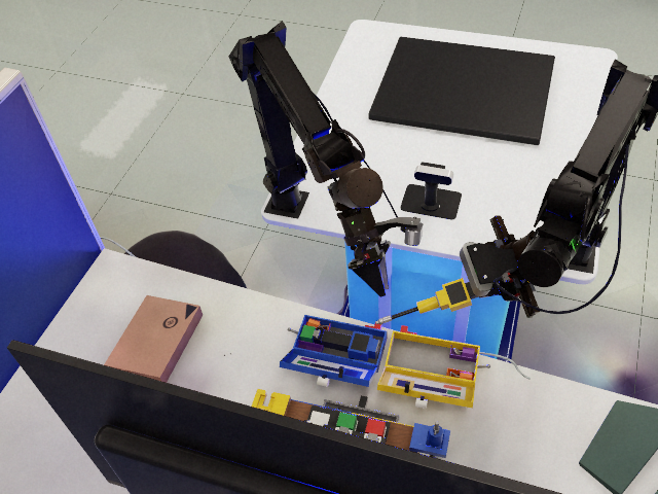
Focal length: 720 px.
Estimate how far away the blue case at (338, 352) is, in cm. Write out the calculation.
Real size ≈ 16.1 cm
Opposite edges: (292, 347), (381, 358)
Size in the image = √((381 - 292)² + (358 - 347)²) = 90 px
Distance from the camera = focal length × real size / size in the image = 720 × 16.1 / 90 = 128.8 cm
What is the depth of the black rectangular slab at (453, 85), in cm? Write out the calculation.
Real size ≈ 39.8 cm
Opposite edges: (383, 75), (547, 100)
Size in the image = √((547 - 383)² + (100 - 75)²) = 166 px
Distance from the camera = focal length × real size / size in the image = 720 × 39.8 / 166 = 172.6 cm
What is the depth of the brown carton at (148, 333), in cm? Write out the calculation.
Real size ≈ 11.6 cm
Opposite edges: (129, 323), (182, 352)
Size in the image = √((182 - 129)² + (352 - 323)²) = 60 px
Distance from the camera = focal length × real size / size in the image = 720 × 11.6 / 60 = 139.2 cm
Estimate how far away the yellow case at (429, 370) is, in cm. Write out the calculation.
Real size ≈ 16.2 cm
Opposite edges: (386, 359), (474, 383)
Size in the image = √((474 - 386)² + (383 - 359)²) = 91 px
Distance from the camera = focal length × real size / size in the image = 720 × 16.2 / 91 = 128.2 cm
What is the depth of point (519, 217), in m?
1.499
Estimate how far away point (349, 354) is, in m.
1.299
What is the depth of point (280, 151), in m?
1.407
